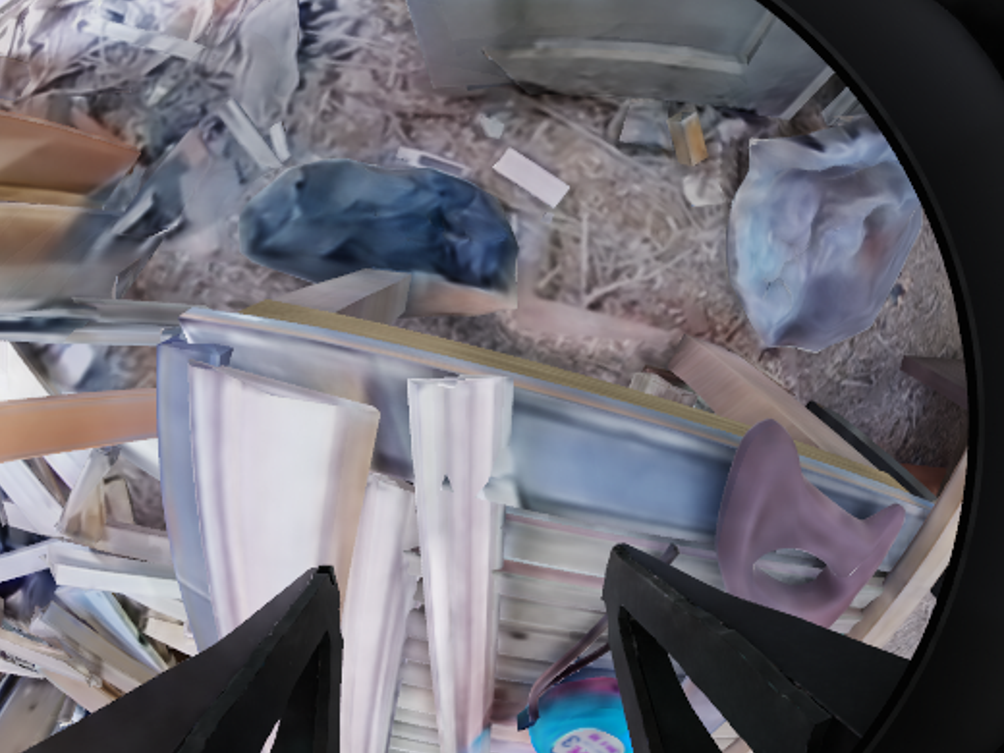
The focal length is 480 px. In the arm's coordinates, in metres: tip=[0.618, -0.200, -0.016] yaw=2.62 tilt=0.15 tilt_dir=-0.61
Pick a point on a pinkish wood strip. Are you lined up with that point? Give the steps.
Pinkish wood strip: pixel (464, 611)
Where the gripper would land: (487, 440)
Offset right in the picture: about -0.010 m
Offset up in the picture: about -0.077 m
Picture right, in the arm's axes = (cos(yaw), sin(yaw)) = (cos(2.62), sin(2.62)) = (-0.867, 0.498)
Picture up, in the arm's axes = (-sin(yaw), cos(yaw)) = (-0.498, -0.867)
Move = offset right * picture right + offset up * picture up = -0.010 * (-0.867, 0.498) + (-0.077) * (-0.498, -0.867) = (0.047, 0.062) m
New position = tip + move = (0.618, -0.200) + (0.047, 0.062) = (0.665, -0.138) m
Distance to move = sqrt(0.047^2 + 0.062^2) = 0.078 m
Lined up (within 0.02 m)? 0.078 >= 0.02, so no
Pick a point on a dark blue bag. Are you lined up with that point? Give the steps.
Dark blue bag: pixel (468, 232)
Where the gripper would land: (487, 440)
Offset right in the picture: about -0.035 m
Offset up in the picture: about 0.055 m
Picture right, in the arm's axes = (cos(yaw), sin(yaw)) = (cos(2.62), sin(2.62)) = (-0.867, 0.498)
Picture up, in the arm's axes = (-sin(yaw), cos(yaw)) = (-0.498, -0.867)
Move = offset right * picture right + offset up * picture up = -0.035 * (-0.867, 0.498) + 0.055 * (-0.498, -0.867) = (0.003, -0.065) m
New position = tip + move = (0.618, -0.200) + (0.003, -0.065) = (0.621, -0.265) m
Distance to move = sqrt(0.003^2 + (-0.065)^2) = 0.065 m
Lined up (within 0.02 m)? 0.065 >= 0.02, so no
